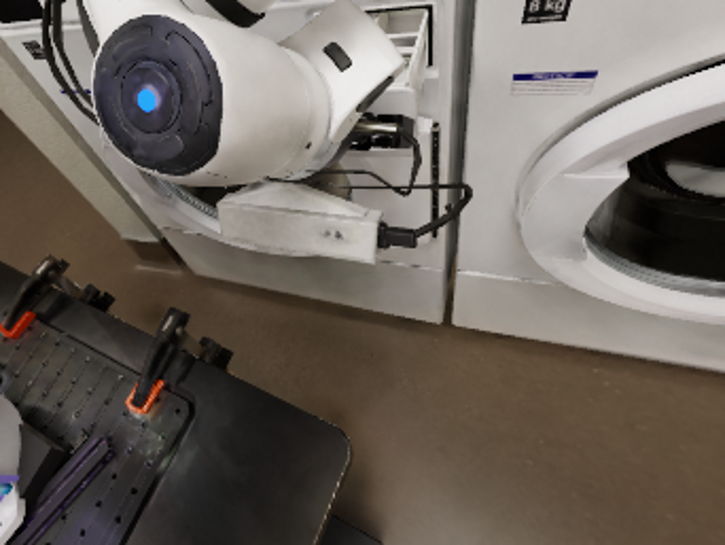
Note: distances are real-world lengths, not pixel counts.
### The spot at pixel (x=164, y=189) and the spot at pixel (x=58, y=503): distance?
approx. 26.5 inches

### Depth of the spot at pixel (x=569, y=467) from the viewer?
approx. 43.8 inches

### Guess how far the spot at pixel (x=41, y=510) is from the lens.
approx. 14.4 inches

### Depth order question: does the spot at pixel (x=367, y=471) come after the spot at pixel (x=164, y=520) going away from the camera? Write 1 for yes and 0 for no.
1

### Determine whether the spot at pixel (x=164, y=189) or the spot at pixel (x=58, y=503) is closer to the camera.
the spot at pixel (x=58, y=503)

### Is the spot at pixel (x=251, y=353) at less than 23 inches from the camera? Write 1 for yes and 0 for no.
0

